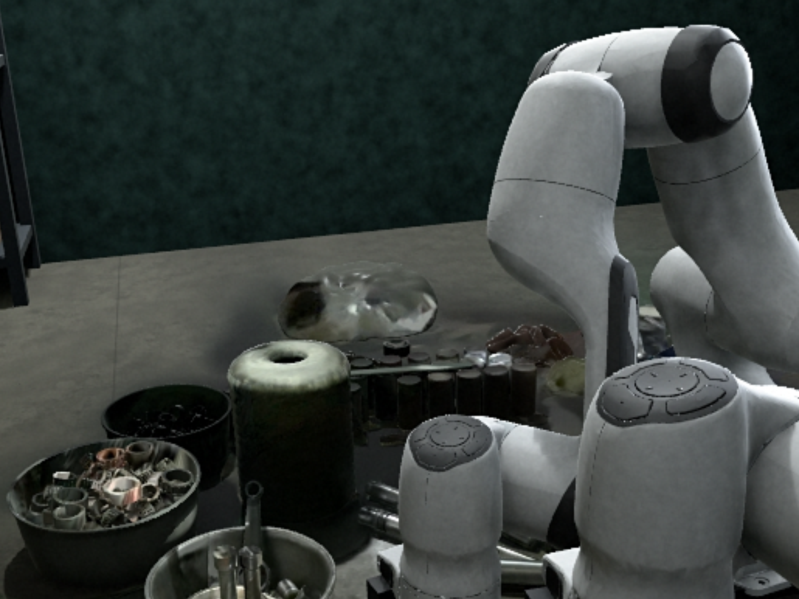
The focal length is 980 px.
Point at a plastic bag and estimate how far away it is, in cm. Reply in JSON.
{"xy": [401, 295], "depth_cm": 204.0}
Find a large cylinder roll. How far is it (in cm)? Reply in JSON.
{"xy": [272, 384], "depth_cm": 131.9}
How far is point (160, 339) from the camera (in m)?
2.140
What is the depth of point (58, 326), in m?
2.257
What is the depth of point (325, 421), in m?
1.347
